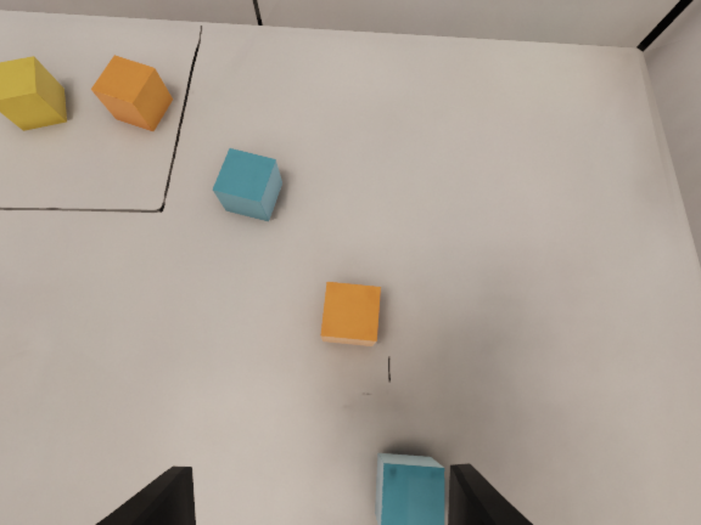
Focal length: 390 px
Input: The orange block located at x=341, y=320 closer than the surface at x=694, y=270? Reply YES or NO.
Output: YES
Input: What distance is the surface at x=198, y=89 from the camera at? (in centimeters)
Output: 38.3 cm
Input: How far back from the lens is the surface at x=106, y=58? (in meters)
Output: 0.391 m
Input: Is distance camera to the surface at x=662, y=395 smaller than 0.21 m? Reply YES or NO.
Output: NO
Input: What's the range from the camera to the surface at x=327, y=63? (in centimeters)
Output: 39.7 cm
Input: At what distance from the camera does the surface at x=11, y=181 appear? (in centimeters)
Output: 34.8 cm
